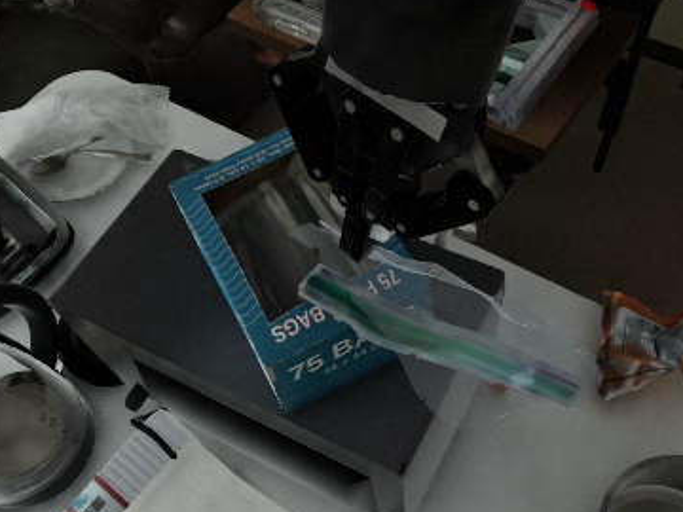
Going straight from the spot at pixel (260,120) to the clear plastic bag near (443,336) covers 1848 millimeters.
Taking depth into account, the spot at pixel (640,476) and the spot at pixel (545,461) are 96 millimeters apart.
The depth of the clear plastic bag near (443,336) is 346 millimeters.
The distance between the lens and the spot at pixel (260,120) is 2111 millimeters.
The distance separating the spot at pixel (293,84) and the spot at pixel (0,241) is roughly 602 millimeters.
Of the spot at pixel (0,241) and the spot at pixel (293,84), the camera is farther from the spot at pixel (0,241).
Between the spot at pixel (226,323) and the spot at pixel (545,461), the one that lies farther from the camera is the spot at pixel (545,461).
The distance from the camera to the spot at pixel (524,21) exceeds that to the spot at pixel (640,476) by 533 millimeters.
